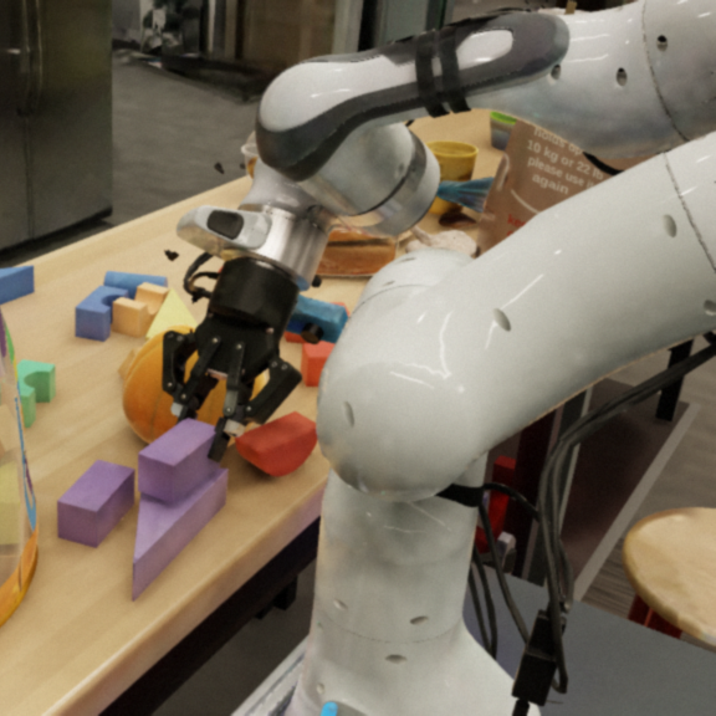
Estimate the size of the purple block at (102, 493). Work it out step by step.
Actual span ~ 8.5 cm
Edge pixels: (64, 539), (126, 466)
Apparent span = sqrt((126 - 64)**2 + (539 - 466)**2) = 96 px
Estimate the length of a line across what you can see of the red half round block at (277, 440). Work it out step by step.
Actual span ~ 5.3 cm
Edge pixels: (269, 421), (291, 472)
Apparent span = sqrt((291 - 269)**2 + (472 - 421)**2) = 56 px
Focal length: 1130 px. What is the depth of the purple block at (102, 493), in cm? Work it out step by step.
Distance = focal length * actual span / apparent span = 1130 * 8.5 / 96 = 100.1 cm
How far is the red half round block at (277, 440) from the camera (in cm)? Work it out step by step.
Distance = focal length * actual span / apparent span = 1130 * 5.3 / 56 = 106.9 cm
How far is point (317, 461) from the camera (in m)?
1.105
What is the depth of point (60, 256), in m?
1.556
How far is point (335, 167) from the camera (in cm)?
89.7
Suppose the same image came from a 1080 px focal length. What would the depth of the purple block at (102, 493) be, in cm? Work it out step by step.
Distance = focal length * actual span / apparent span = 1080 * 8.5 / 96 = 95.6 cm
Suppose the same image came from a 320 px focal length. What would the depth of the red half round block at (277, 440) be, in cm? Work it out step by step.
Distance = focal length * actual span / apparent span = 320 * 5.3 / 56 = 30.3 cm
